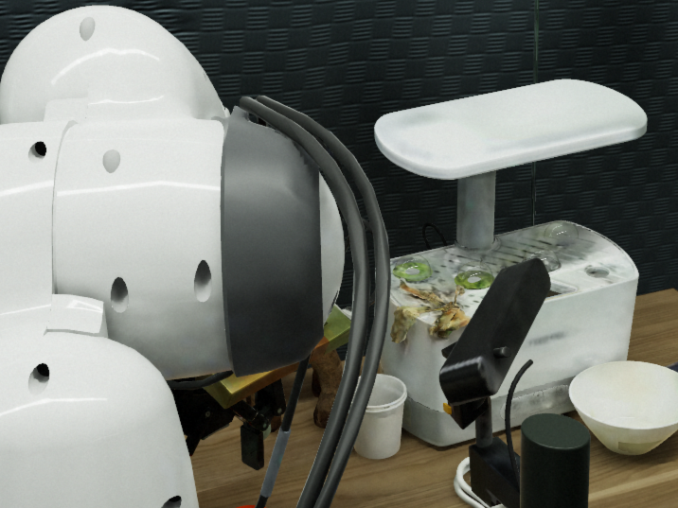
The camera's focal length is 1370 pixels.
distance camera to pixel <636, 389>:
1.39 m
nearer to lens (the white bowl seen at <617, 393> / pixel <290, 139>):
Pixel <290, 139>
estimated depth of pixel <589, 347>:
1.37 m
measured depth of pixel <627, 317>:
1.37 m
